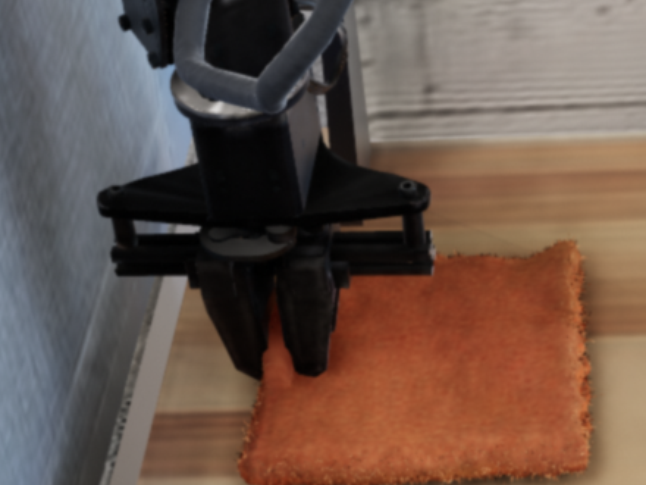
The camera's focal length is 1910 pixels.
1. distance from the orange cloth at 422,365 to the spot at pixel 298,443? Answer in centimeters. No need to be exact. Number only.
5
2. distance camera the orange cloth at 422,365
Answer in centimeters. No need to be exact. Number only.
60
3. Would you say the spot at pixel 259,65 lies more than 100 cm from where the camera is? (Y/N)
N
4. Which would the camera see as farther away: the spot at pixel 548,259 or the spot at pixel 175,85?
spot at pixel 548,259
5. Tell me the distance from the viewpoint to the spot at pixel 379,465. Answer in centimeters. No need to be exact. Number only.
57
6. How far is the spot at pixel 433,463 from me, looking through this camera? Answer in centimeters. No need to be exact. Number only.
56
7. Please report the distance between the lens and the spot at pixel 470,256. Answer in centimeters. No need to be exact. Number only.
64
